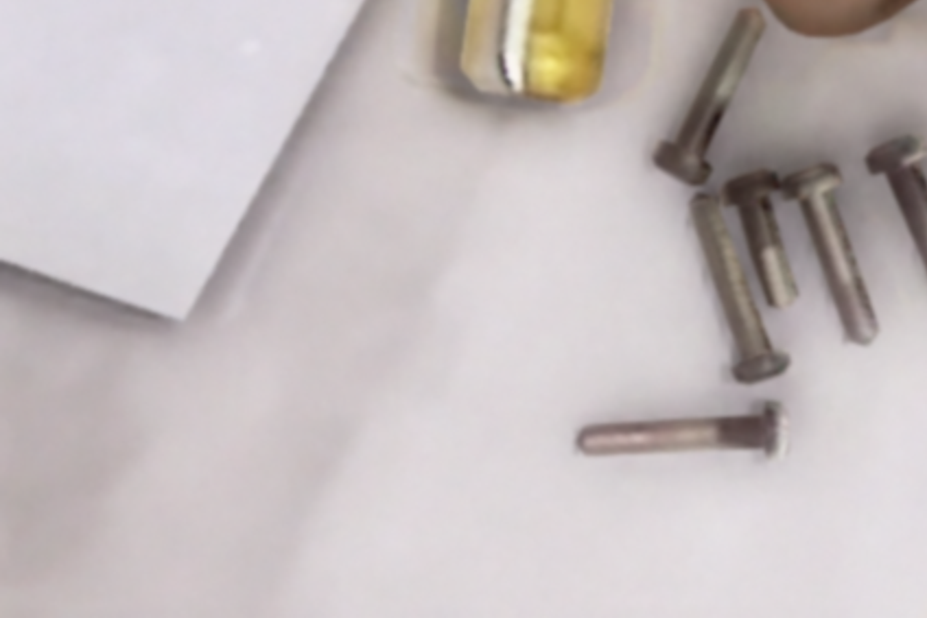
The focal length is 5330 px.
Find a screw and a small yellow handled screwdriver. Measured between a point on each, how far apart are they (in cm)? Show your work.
Screw: at (744, 322), depth ≈ 57.9 cm
Small yellow handled screwdriver: at (543, 46), depth ≈ 57.0 cm
Gap across the image ≈ 3.7 cm
Depth gap = 57.9 − 57.0 = 0.9 cm
Straight-line distance = √(gap across the image² + depth gap²) = √(3.7² + 0.9²) = 3.8 cm
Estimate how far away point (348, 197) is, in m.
0.582
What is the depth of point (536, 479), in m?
0.580
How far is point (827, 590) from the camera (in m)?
0.581
